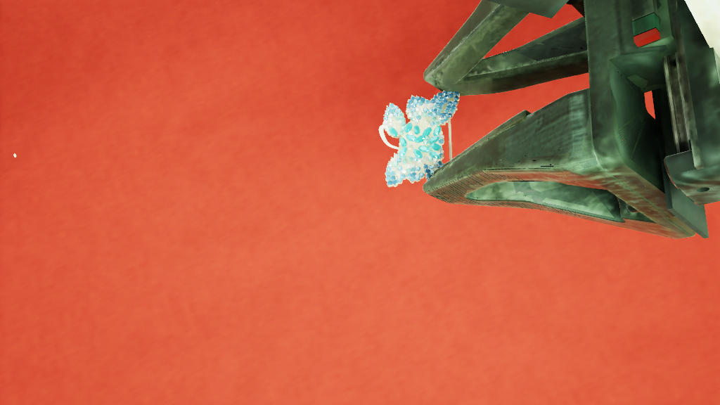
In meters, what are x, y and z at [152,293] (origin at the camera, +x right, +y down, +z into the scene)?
(-0.112, 0.049, 0.363)

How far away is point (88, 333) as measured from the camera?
1.178ft

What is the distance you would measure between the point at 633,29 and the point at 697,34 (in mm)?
13

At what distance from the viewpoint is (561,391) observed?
0.33 m

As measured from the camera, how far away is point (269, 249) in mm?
365

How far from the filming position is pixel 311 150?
1.257ft

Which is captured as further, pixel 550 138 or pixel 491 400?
pixel 491 400

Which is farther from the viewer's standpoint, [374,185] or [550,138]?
[374,185]

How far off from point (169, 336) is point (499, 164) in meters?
0.23

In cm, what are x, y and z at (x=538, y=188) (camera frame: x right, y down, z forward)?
(5.7, -0.5, 21.5)

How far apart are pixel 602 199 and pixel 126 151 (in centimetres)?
28.1

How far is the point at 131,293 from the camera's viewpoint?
1.195 ft

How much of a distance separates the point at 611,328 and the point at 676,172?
0.722ft

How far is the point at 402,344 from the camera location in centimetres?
34.5

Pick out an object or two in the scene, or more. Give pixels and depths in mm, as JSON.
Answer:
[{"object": "brooch", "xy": [408, 160], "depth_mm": 241}]

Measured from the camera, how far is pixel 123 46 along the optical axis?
41.3cm

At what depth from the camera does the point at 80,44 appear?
416mm

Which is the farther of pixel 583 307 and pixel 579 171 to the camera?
pixel 583 307
